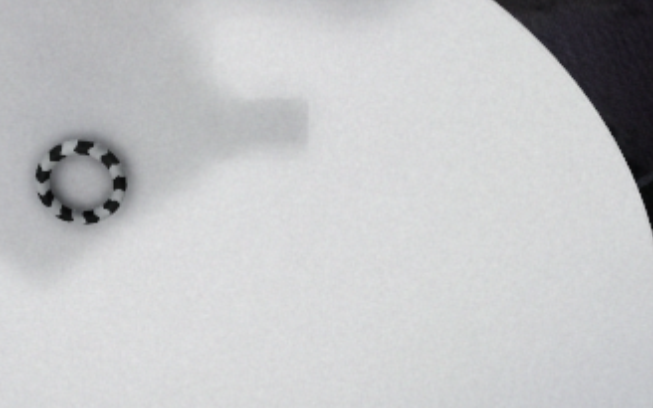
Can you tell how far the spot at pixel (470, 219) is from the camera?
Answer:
0.545 m.
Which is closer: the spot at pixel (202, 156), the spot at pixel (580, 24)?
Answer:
The spot at pixel (202, 156).
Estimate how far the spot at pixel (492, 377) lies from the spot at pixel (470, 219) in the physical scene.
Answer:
0.150 m.
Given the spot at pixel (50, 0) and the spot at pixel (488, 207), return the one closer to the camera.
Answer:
The spot at pixel (50, 0).
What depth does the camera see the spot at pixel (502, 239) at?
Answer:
0.558 m.
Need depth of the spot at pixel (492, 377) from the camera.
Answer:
0.614 m.
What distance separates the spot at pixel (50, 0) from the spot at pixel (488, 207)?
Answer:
0.330 m.
